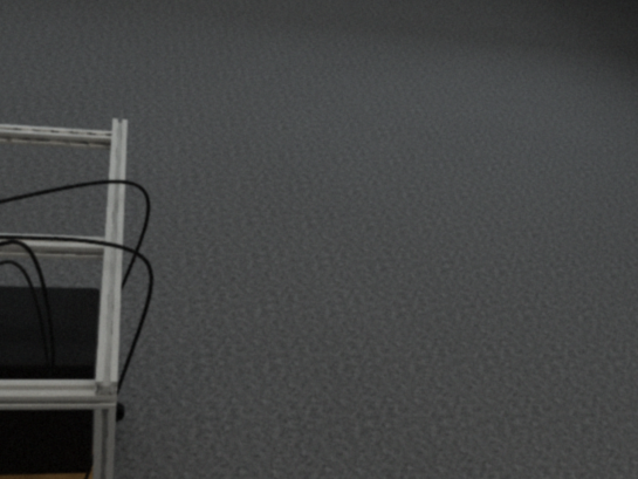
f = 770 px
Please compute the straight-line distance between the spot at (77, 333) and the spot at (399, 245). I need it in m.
approx. 1.1 metres
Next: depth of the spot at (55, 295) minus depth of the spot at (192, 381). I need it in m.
approx. -0.4 metres
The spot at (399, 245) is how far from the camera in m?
approx. 2.0 metres
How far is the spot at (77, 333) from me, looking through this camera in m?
approx. 1.1 metres
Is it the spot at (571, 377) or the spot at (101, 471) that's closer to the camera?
the spot at (101, 471)
